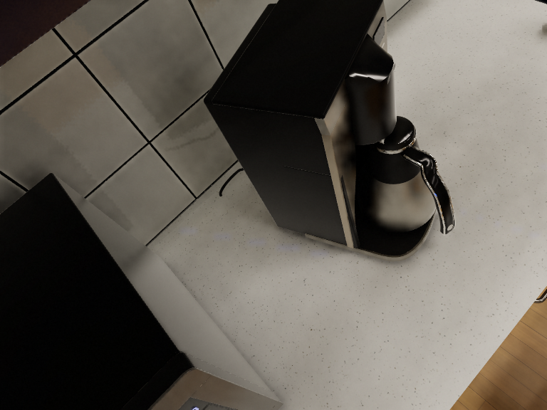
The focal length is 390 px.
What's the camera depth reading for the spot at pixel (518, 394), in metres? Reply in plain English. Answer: The estimated depth of the spot at pixel (518, 394) from the camera is 1.258 m.
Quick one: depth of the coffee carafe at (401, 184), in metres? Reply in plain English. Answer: Along the camera's viewing axis, the coffee carafe at (401, 184) is 0.604 m out.
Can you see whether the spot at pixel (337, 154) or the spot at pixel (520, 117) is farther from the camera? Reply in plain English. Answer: Between the spot at pixel (337, 154) and the spot at pixel (520, 117), the object deeper in the scene is the spot at pixel (520, 117).
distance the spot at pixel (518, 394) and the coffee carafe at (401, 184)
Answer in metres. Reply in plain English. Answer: The 3D distance between the spot at pixel (518, 394) and the coffee carafe at (401, 184) comes to 1.099 m.
